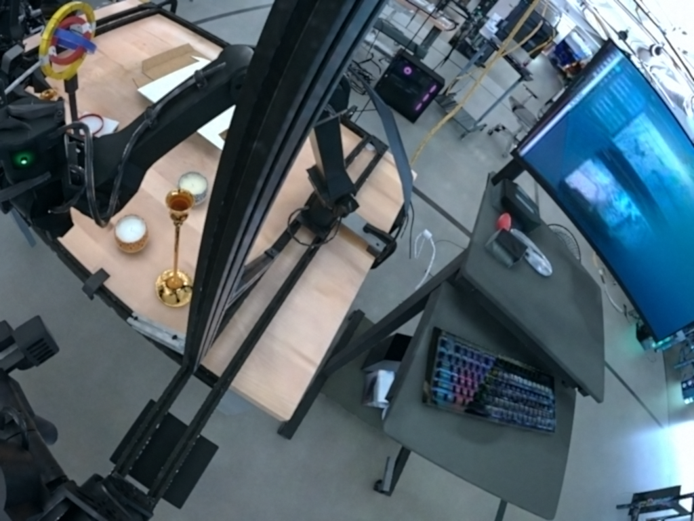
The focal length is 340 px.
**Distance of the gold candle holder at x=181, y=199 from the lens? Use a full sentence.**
The camera sees the gold candle holder at x=181, y=199 at a depth of 344 mm.

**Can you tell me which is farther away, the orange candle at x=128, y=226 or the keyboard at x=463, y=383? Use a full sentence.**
Ranking the orange candle at x=128, y=226 and the keyboard at x=463, y=383 by depth, the farther comes out as the keyboard.

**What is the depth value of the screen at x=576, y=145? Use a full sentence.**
The estimated depth of the screen at x=576, y=145 from the camera is 645 mm.

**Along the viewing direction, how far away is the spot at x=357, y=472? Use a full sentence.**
The spot at x=357, y=472 lies at roughly 1274 mm from the camera.

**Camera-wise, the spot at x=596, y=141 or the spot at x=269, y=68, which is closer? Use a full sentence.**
Of the spot at x=596, y=141 and the spot at x=269, y=68, the lower depth value goes to the spot at x=269, y=68.

